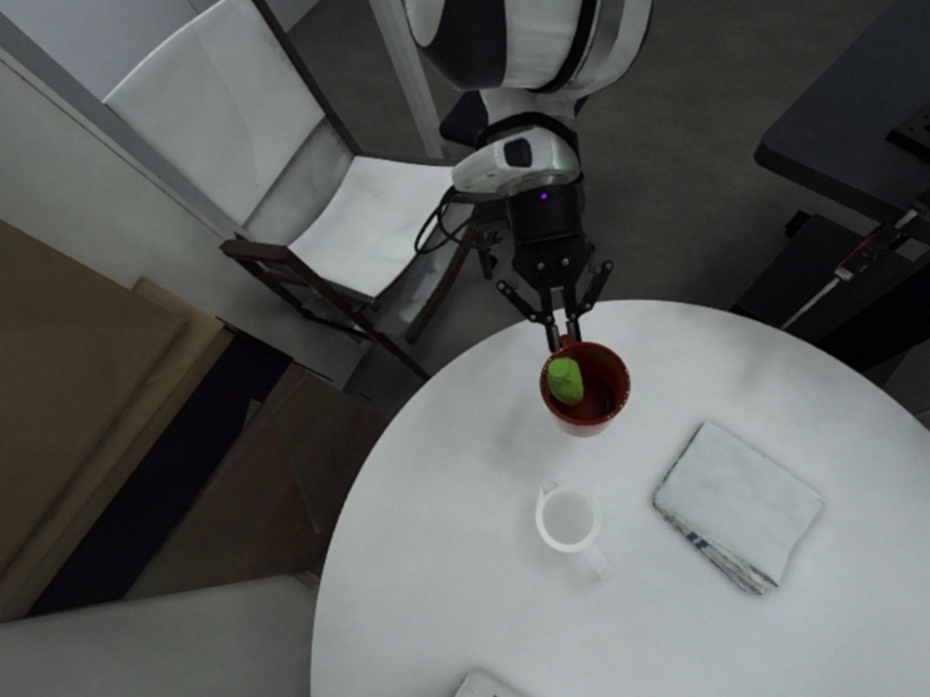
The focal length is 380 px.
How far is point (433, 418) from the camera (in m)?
0.615
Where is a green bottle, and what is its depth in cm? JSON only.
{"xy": [571, 382], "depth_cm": 35.6}
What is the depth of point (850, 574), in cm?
47.6
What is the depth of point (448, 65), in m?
0.253
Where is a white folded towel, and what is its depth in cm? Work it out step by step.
Position in the image: (747, 504)
Endpoints: (705, 555), (769, 460)
Size in the image = sqrt((769 - 705)^2 + (555 - 460)^2) = 115 px
Physical size ≈ 15.4 cm
Depth = focal length * physical size / size in the image = 380 * 15.4 / 115 = 50.9 cm
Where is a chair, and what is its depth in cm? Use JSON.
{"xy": [274, 88], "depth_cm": 89.4}
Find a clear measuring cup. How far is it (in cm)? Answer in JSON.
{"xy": [581, 518], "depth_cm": 53.3}
